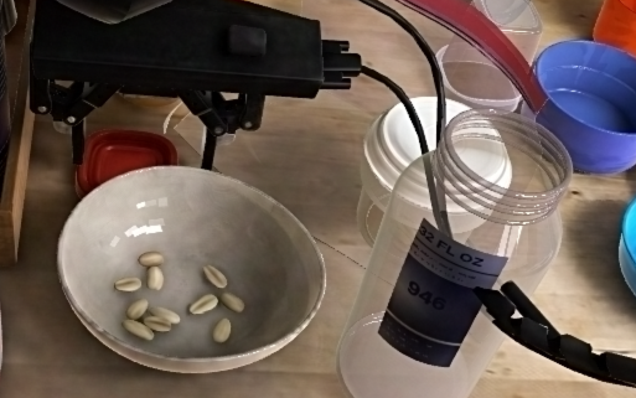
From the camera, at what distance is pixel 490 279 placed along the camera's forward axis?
0.453m

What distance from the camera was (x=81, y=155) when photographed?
62.0cm

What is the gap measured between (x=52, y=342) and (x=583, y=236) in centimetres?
37.6

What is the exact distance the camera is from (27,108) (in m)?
0.623

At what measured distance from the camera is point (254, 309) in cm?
58.7

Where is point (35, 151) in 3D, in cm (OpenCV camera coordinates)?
(-19.3, -3.2, 65.2)

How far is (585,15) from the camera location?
891 millimetres

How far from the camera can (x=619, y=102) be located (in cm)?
79.2

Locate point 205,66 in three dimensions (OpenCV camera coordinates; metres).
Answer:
(-0.054, -0.064, 0.462)

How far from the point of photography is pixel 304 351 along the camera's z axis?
0.587m

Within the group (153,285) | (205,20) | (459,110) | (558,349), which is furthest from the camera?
(459,110)

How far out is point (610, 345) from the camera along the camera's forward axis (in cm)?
63.7

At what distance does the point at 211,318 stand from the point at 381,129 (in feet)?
0.516

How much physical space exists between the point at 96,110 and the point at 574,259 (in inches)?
13.97

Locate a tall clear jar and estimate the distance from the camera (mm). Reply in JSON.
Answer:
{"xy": [430, 234], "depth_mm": 449}

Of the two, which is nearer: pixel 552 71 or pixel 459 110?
pixel 459 110

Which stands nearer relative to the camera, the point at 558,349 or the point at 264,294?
the point at 558,349

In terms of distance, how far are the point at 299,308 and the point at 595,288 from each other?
0.727 feet
